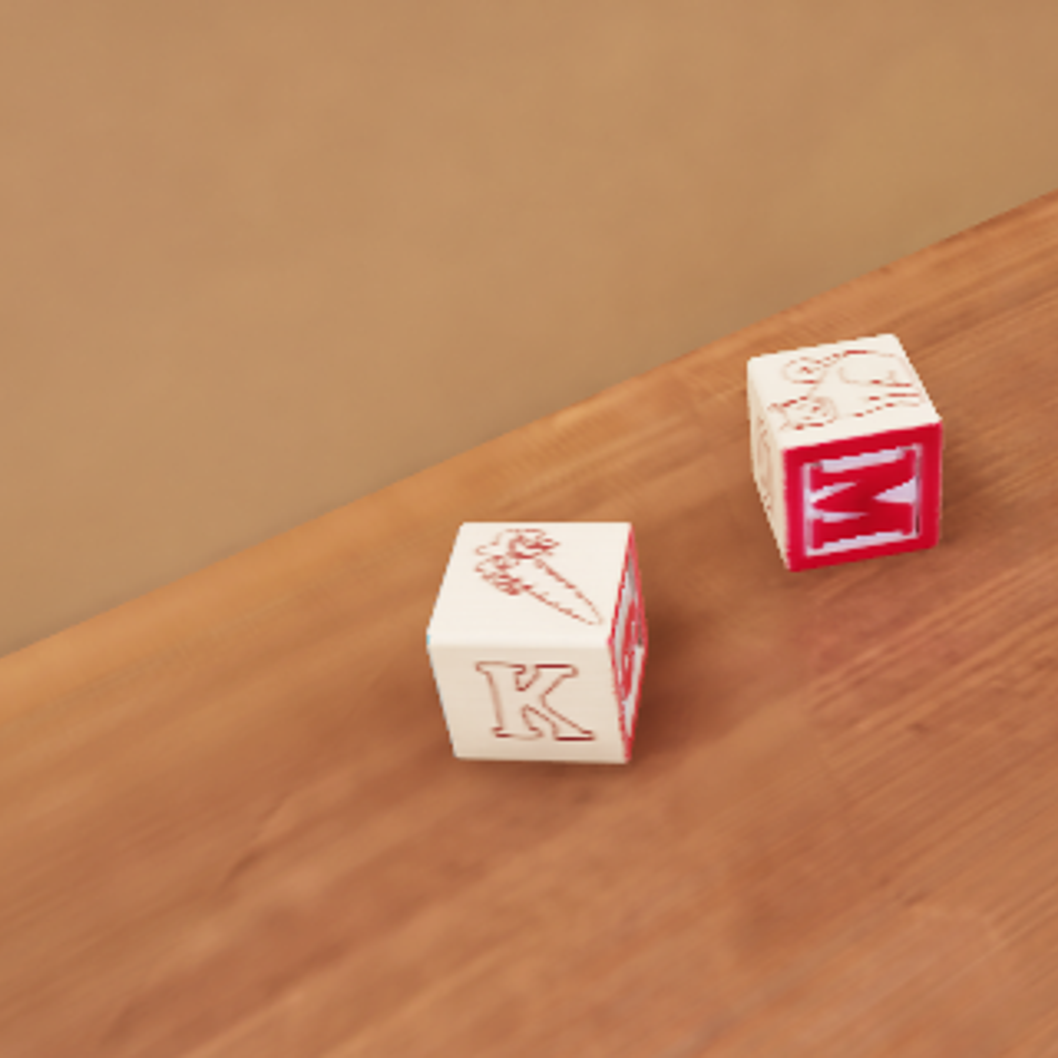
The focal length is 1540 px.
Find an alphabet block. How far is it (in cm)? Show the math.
Position in the image: (828, 487)
Edge pixels: (830, 344), (866, 558)
Apparent size = sqrt((866 - 830)**2 + (558 - 344)**2) = 217 px
Actual size ~ 4.1 cm
Distance from the camera = focal length * actual size / apparent size = 1540 * 4.1 / 217 = 29.1 cm
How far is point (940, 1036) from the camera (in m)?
0.21
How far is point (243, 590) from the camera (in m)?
0.31
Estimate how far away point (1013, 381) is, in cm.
33.1
